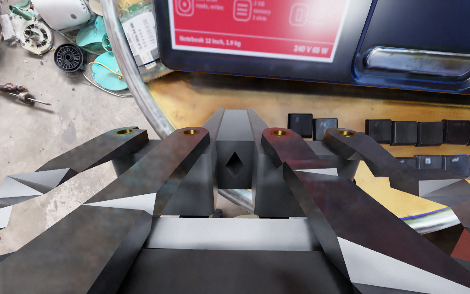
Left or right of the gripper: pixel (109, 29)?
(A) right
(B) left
(B)

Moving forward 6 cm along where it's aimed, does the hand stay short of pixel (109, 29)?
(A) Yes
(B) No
(B)

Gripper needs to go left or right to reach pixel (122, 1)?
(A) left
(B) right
(A)

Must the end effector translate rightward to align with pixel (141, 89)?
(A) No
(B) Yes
(A)

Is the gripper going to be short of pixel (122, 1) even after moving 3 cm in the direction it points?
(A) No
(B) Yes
(B)

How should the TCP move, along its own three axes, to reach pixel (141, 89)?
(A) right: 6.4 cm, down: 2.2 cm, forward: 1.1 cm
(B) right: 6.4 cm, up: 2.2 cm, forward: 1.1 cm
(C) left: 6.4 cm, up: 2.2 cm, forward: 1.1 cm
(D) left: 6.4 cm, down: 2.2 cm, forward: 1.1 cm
(C)

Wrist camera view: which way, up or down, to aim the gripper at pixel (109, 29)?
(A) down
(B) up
(B)

